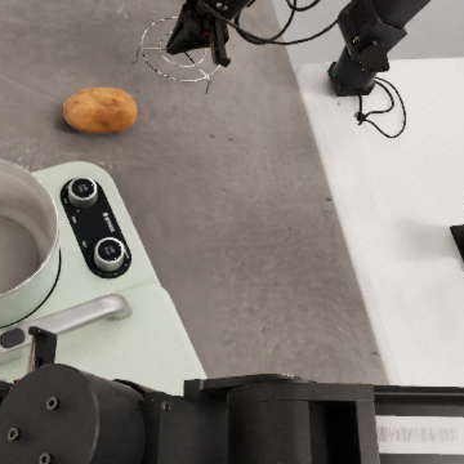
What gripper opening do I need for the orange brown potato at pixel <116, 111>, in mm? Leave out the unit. 59
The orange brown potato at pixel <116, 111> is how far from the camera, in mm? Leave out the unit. 807
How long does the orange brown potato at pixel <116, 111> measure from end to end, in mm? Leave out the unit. 95
